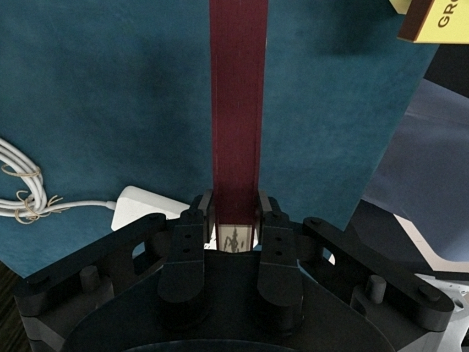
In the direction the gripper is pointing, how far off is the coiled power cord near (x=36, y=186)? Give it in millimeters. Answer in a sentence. In the pointing direction, the distance still to close between the jaws and the coiled power cord near (x=36, y=186) is 152 mm.
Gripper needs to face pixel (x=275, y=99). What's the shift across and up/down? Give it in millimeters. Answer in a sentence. To aim the arm at pixel (x=275, y=99), jog it 44 mm to the right and 76 mm up.
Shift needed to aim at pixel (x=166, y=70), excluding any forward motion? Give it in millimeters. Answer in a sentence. The sideways and vertical offset from the gripper's axis to pixel (x=166, y=70) is 75 mm to the left and 104 mm up.
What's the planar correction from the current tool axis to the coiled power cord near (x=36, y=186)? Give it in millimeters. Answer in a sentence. The in-plane displacement from the gripper axis to the coiled power cord near (x=36, y=186) amounts to 291 mm to the left and 42 mm down.
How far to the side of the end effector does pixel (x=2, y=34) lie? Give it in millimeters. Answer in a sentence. The arm's lateral step to align the jaws with pixel (x=2, y=34) is 229 mm to the left.
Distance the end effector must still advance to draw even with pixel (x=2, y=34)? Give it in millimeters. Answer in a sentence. In the pointing direction, the distance still to close between the jaws and pixel (x=2, y=34) is 98 mm.
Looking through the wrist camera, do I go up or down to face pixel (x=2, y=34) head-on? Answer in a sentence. In the gripper's camera frame, the direction toward pixel (x=2, y=34) is up.
